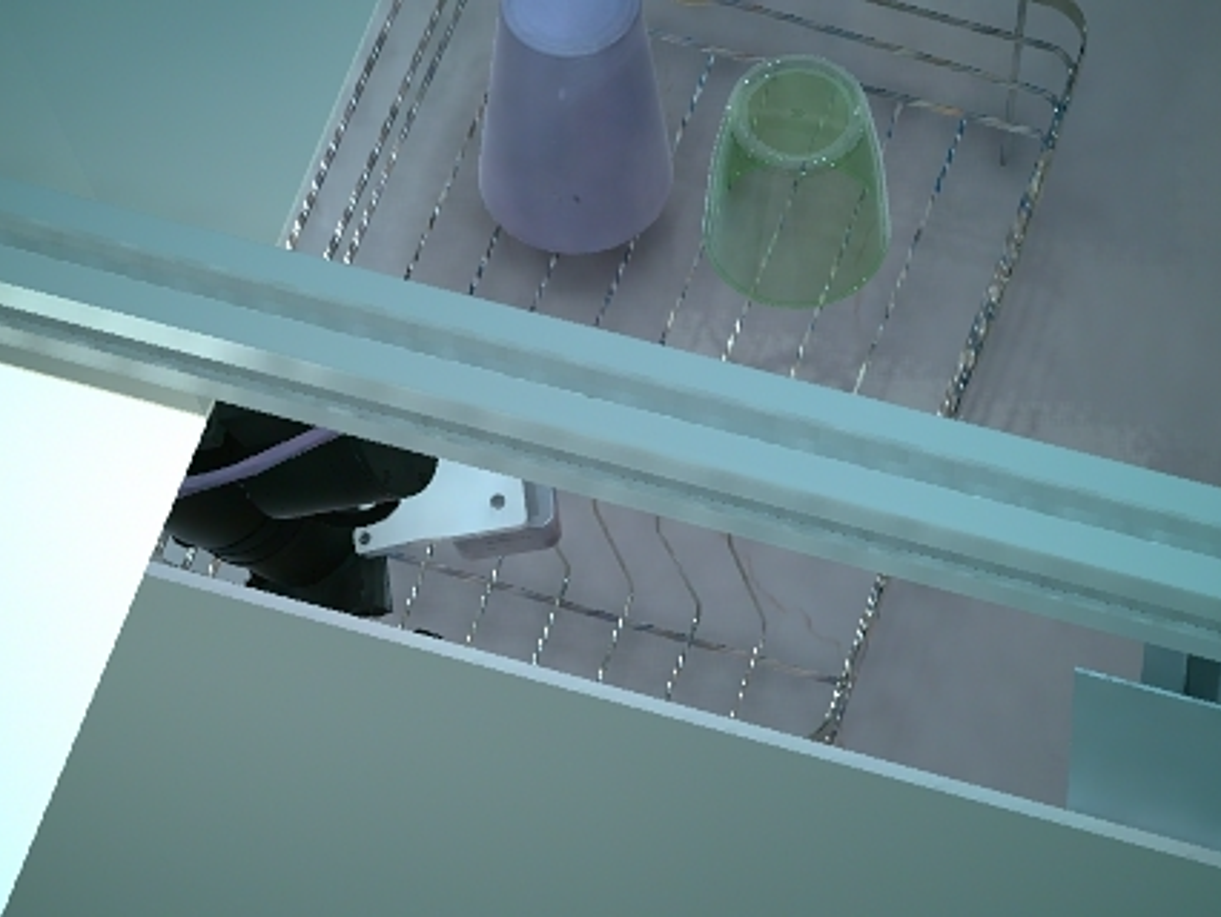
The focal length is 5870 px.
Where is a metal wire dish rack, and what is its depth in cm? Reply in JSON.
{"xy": [978, 336], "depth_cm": 252.2}
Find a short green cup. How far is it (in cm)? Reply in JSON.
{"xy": [775, 138], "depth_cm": 253.9}
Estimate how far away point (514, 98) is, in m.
2.55
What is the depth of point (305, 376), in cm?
140.8
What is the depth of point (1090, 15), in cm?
271.4
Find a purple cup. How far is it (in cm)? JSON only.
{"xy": [566, 144], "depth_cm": 255.9}
